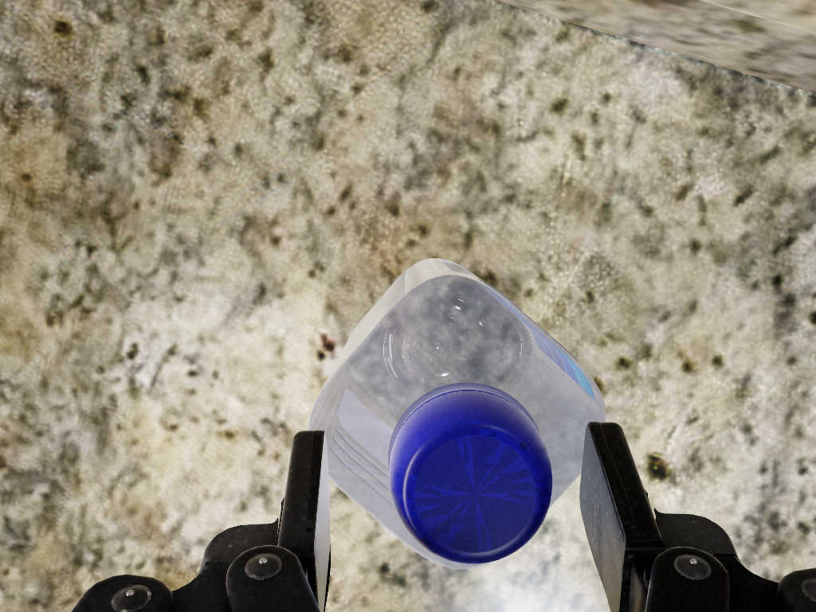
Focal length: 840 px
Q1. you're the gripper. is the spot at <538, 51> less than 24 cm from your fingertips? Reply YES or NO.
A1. YES.

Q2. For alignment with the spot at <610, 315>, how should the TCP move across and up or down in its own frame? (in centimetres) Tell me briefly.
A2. Move 6.9 cm to the right and 3.7 cm down.

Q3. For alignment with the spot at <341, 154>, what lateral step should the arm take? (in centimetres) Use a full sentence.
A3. Centering the tool tip on the spot at <341, 154> calls for a sideways translation of 3.6 cm to the left.

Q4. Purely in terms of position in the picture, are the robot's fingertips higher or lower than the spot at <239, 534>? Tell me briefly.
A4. The robot's fingertips are higher in the picture.

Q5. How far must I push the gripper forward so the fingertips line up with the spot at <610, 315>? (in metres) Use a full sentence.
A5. Only counting the approach direction, the spot at <610, 315> is forward of the fingertip plane by 0.146 m.

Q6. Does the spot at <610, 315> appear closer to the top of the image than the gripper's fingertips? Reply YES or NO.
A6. YES.

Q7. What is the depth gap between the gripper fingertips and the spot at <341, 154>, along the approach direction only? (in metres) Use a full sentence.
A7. In the gripper's forward direction, the gap from the tips to the spot at <341, 154> measures 0.168 m.

